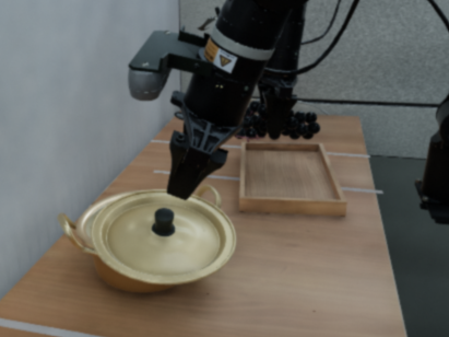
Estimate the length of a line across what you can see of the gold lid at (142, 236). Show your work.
Real size ≈ 16.8 cm
Edge pixels: (90, 236), (235, 236)
Size in pixels = 235 - 90 = 145 px
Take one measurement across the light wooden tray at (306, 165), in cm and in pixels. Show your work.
Real size ≈ 15.7 cm
Edge pixels: (240, 176), (337, 180)
Size in pixels = sqrt((337 - 240)^2 + (180 - 176)^2) = 97 px
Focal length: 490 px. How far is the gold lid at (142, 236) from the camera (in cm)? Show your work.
Distance from the camera = focal length * real size / size in pixels = 490 * 16.8 / 145 = 56.8 cm
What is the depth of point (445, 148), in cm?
73.2
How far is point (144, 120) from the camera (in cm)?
104.1
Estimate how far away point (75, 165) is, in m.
0.749
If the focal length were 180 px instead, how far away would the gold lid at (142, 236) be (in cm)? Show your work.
Distance from the camera = focal length * real size / size in pixels = 180 * 16.8 / 145 = 20.9 cm
